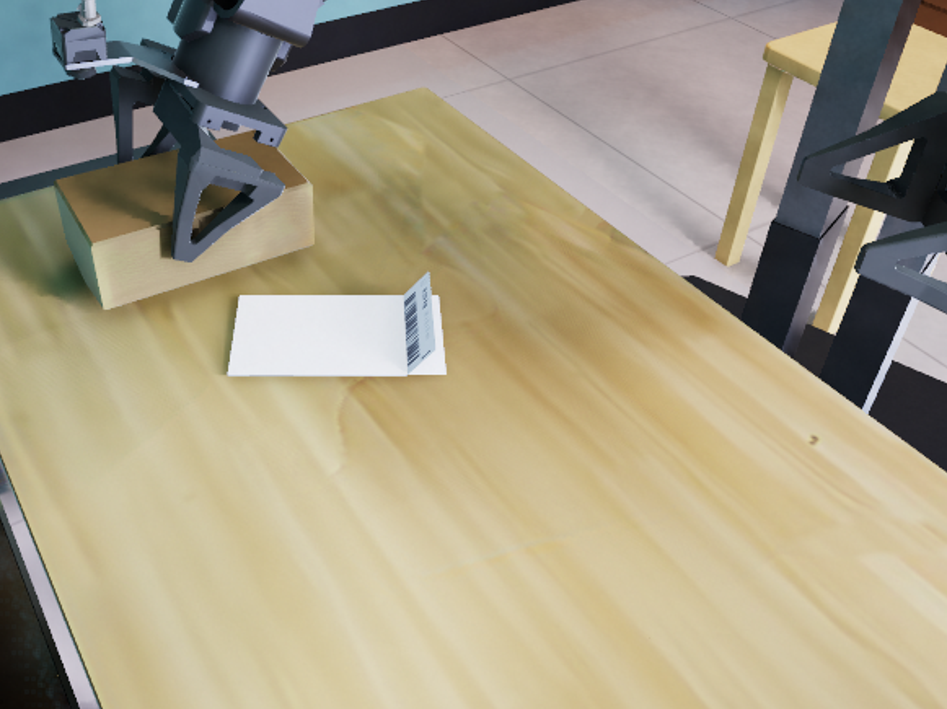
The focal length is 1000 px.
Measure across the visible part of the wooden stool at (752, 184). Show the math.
Physical size ≈ 45.8 cm
Edge pixels: (727, 266), (801, 32)
Size in the image = √((801 - 727)² + (266 - 32)²) = 245 px
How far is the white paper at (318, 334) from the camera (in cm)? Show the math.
Physical size ≈ 10.7 cm
Edge pixels: (233, 334), (405, 334)
Size in the image = 405 - 233 = 172 px
Distance from the camera = focal length · physical size / size in the image = 1000 · 10.7 / 172 = 62.2 cm
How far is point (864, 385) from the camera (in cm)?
102.2
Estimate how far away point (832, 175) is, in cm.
50.3
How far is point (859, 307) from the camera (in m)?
0.984
